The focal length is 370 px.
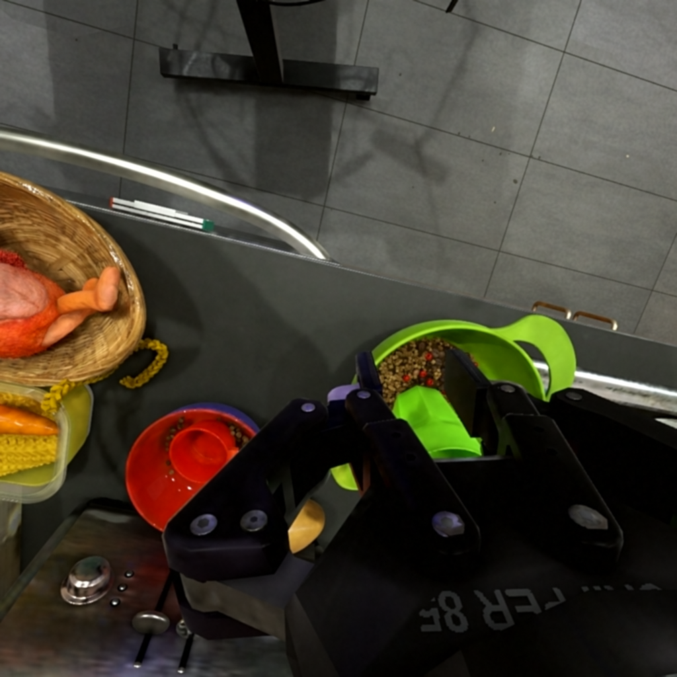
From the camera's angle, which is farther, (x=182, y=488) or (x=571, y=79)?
(x=571, y=79)

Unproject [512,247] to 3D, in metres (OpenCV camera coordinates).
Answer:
(0.587, -0.307, 1.267)

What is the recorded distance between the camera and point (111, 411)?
406 mm

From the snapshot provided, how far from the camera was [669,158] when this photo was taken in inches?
48.68

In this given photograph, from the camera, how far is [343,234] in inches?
47.59

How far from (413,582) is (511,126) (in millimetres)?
1413

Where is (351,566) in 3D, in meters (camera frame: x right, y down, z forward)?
(0.002, 0.041, 0.067)

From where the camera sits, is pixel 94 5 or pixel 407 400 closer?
pixel 407 400

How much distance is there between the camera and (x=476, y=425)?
0.134m

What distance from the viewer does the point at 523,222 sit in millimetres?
1249

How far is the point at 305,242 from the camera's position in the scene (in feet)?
1.484

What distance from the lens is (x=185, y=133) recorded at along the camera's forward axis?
3.605 ft

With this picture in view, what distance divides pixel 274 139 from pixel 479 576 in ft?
4.113

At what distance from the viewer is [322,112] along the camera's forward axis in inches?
43.92

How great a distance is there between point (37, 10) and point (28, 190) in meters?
1.176

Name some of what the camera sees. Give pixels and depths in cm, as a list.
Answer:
- bird toy (47, 318): 31.4 cm
- white rods (162, 213): 39.6 cm

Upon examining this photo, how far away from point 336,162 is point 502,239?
23.73 inches

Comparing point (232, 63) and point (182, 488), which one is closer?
point (182, 488)
